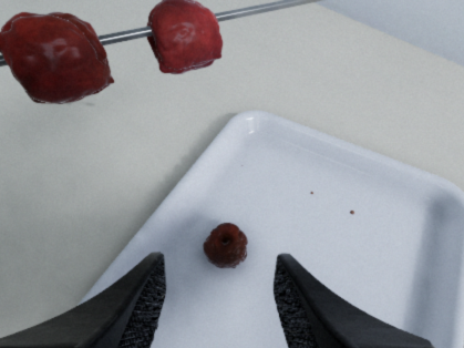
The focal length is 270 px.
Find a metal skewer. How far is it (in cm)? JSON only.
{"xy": [267, 7], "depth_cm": 9.6}
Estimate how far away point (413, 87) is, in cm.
28.3
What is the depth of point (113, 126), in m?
0.24
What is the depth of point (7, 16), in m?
0.34
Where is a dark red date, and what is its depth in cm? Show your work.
Location: (223, 247)
Opposite edges: (210, 263), (242, 231)
Apparent size = √((242 - 210)² + (263 - 231)²) = 45 px
Physical size ≈ 2.8 cm
Depth = focal length × physical size / apparent size = 270 × 2.8 / 45 = 16.8 cm
